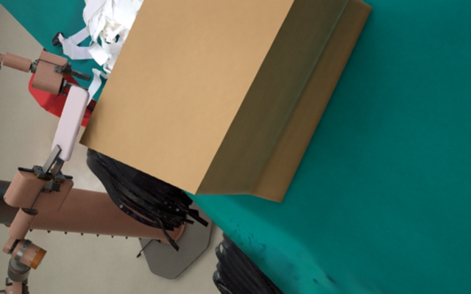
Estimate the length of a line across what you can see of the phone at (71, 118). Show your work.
True size ≈ 17.3 cm
Opposite edges: (59, 157), (81, 88)
Size in the image = √((81 - 59)² + (157 - 88)²) = 72 px
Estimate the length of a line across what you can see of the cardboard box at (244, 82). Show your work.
True size ≈ 49.4 cm
Opposite edges: (129, 30), (320, 117)
Size in the image = √((320 - 129)² + (117 - 30)²) = 210 px
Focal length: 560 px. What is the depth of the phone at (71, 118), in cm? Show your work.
Distance from the camera = focal length × true size / size in the image = 560 × 17.3 / 72 = 134.6 cm
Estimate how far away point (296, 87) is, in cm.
120.5
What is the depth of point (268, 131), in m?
1.204
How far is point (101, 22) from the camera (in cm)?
191.1
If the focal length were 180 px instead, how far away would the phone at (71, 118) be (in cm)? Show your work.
Distance from the camera = focal length × true size / size in the image = 180 × 17.3 / 72 = 43.2 cm
